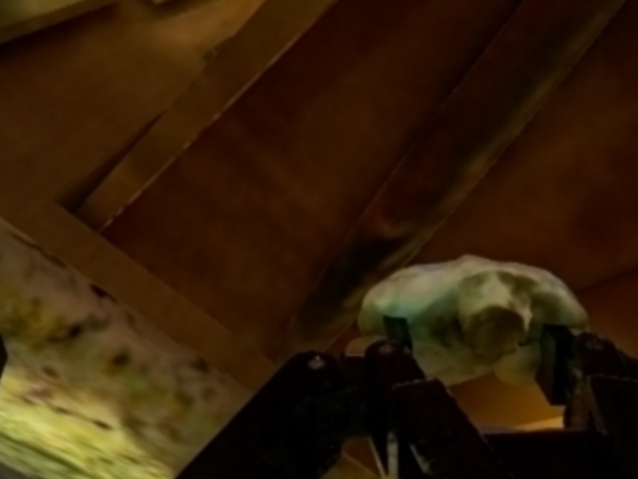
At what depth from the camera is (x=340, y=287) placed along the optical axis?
28.2 centimetres

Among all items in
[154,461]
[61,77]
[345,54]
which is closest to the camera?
[154,461]

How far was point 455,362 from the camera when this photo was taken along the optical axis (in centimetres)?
15.3

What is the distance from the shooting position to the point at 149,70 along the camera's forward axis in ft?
0.943

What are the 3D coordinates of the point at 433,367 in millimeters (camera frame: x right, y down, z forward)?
(44, 46, 154)

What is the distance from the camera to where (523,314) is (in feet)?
0.388

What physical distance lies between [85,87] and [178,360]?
16.6cm

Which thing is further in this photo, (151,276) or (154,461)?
(151,276)

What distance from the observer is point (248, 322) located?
0.410m

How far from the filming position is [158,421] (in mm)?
165

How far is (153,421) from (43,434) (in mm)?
64

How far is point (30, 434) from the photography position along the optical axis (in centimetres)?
20.3

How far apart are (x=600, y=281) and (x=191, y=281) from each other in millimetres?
317

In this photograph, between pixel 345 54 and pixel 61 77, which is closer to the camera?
pixel 345 54

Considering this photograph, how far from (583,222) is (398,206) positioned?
4.62 inches

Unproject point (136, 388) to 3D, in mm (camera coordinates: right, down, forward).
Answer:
(-57, 49, 161)

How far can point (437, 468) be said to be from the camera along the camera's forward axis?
0.234 feet
